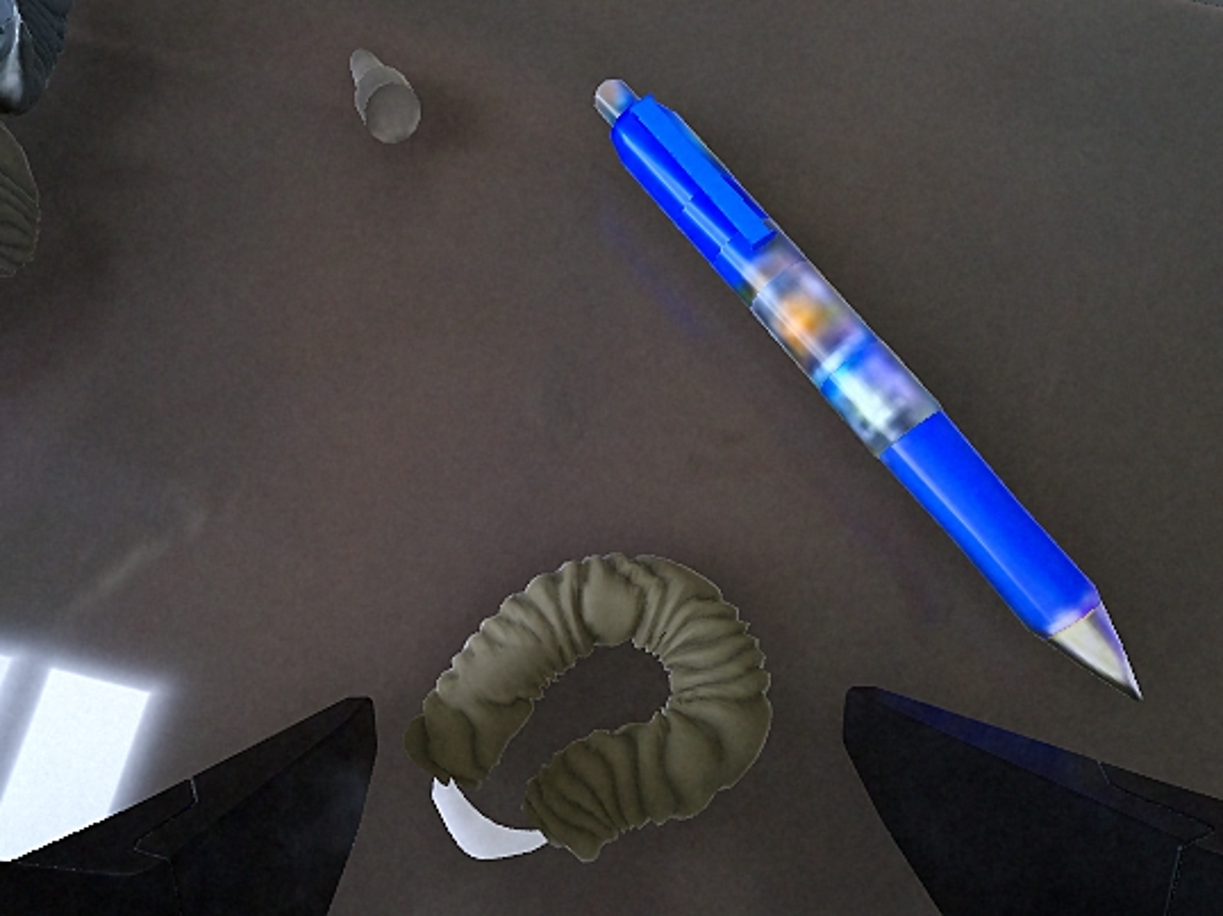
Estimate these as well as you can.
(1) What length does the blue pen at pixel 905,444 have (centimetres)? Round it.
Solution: 15 cm
